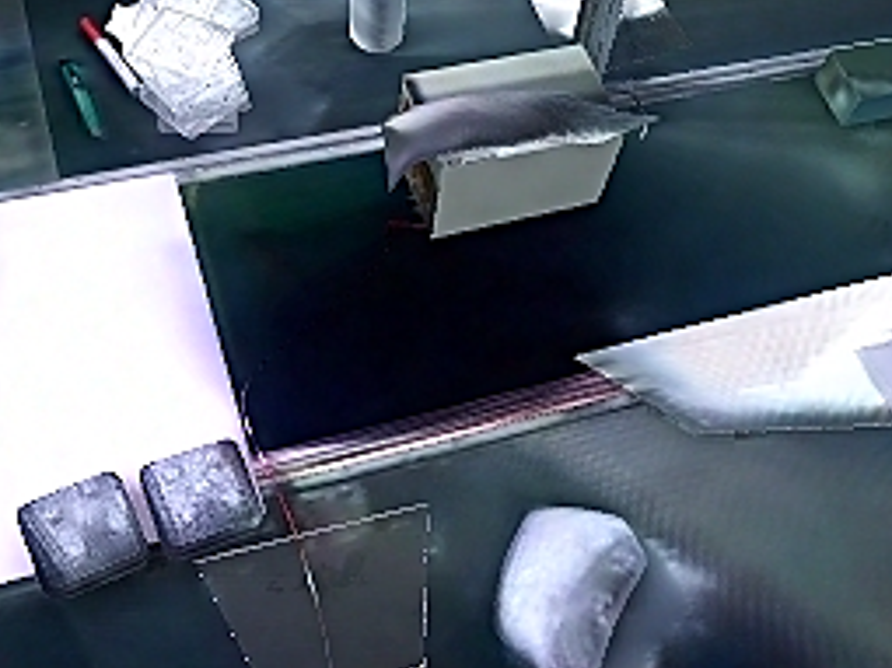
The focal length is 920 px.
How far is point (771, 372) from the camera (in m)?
1.19
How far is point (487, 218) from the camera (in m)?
1.22
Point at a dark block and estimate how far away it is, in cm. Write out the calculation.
Pixel: (71, 543)
Endpoints: (32, 556), (135, 514)
Size in pixels = √((135 − 32)² + (556 − 514)²) = 111 px
Real size ≈ 10.9 cm
Depth = focal length × real size / size in pixels = 920 × 10.9 / 111 = 90.3 cm
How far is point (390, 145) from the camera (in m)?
1.11
